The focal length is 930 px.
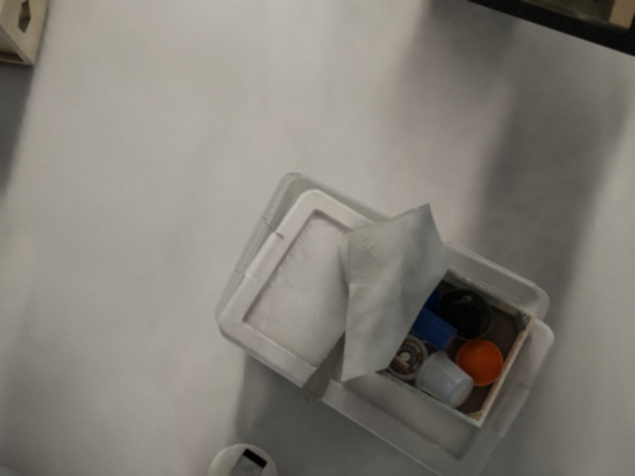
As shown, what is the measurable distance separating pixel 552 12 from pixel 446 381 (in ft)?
5.405

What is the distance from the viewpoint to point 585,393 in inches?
45.58

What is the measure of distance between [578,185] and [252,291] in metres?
0.457

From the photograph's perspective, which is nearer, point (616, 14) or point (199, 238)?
point (199, 238)

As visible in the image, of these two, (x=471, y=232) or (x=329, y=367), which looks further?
(x=471, y=232)

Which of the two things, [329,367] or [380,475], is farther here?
[380,475]

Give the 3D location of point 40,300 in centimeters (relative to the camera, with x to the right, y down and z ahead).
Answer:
(-34.7, 7.9, 116.8)

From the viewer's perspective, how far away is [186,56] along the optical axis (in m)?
1.229

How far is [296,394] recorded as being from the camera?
1.152 meters

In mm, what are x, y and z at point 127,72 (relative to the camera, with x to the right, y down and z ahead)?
(-249, -216, 1223)

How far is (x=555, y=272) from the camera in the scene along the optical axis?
118.4 centimetres

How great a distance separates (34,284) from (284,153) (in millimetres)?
356

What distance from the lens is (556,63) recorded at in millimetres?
1234

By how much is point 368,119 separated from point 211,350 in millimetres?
359

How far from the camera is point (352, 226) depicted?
1.074 meters

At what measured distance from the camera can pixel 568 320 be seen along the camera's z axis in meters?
1.174

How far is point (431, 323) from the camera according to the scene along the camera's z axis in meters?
0.991
